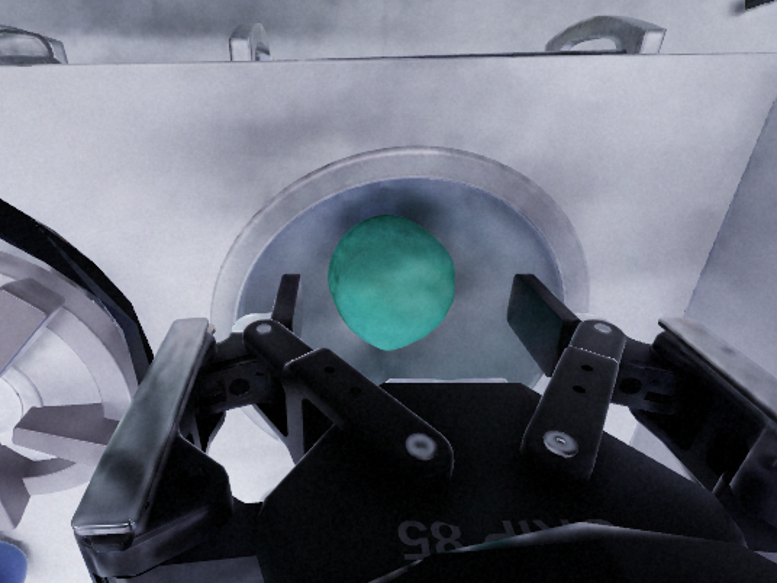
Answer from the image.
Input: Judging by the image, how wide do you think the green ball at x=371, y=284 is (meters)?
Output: About 0.061 m, judging by the image.
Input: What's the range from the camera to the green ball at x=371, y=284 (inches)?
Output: 6.9 in from the camera.
